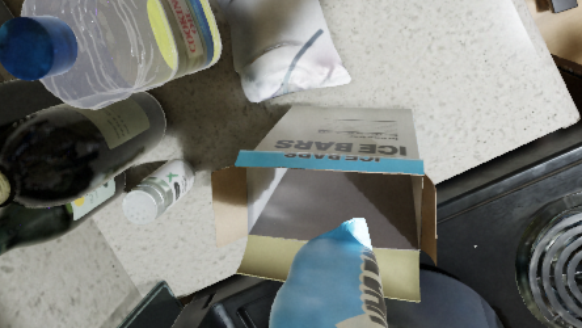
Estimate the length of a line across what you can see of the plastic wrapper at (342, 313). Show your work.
Real size ~ 4.2 cm
Opposite edges: (270, 313), (386, 313)
Size in pixels = 386 - 270 = 116 px
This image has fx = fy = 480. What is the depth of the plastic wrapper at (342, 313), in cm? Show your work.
Distance from the camera = focal length * real size / size in pixels = 480 * 4.2 / 116 = 17.4 cm
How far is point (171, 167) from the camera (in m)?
0.582
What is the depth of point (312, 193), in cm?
48.8
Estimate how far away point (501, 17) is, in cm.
53.4
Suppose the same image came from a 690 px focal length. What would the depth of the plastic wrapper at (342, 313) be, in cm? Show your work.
Distance from the camera = focal length * real size / size in pixels = 690 * 4.2 / 116 = 25.0 cm
